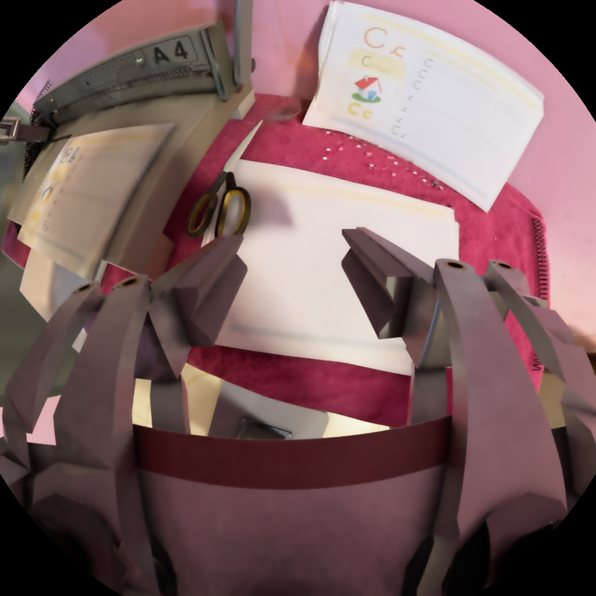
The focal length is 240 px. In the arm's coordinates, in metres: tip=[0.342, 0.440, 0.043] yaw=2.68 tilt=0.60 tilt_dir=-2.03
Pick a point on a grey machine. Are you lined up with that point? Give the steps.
Grey machine: at (174, 91)
Where the gripper would land if lowered straight down: (296, 276)
Offset right in the picture ≈ -0.115 m
Offset up in the picture ≈ 0.194 m
Picture right, in the arm's axes = (cos(yaw), sin(yaw)) = (cos(2.68), sin(2.68)) = (-0.895, 0.445)
Picture up, in the arm's axes = (-sin(yaw), cos(yaw)) = (-0.445, -0.895)
Move = offset right × picture right + offset up × picture up = -0.115 × (-0.895, 0.445) + 0.194 × (-0.445, -0.895) = (0.017, -0.225) m
Target = tip + move = (0.342, 0.440) + (0.017, -0.225) = (0.359, 0.215) m
Length of the move = √(0.017² + (-0.225)²) = 0.226 m
Lined up (within 0.02 m)? 0.226 ≥ 0.02, so no
